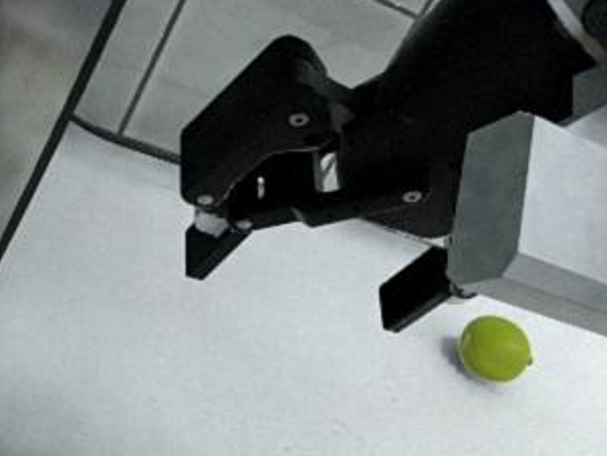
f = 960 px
Operator: Please work out how wide the green fruit is.
[A] 134 mm
[B] 61 mm
[C] 28 mm
[D] 292 mm
Robot: [B] 61 mm
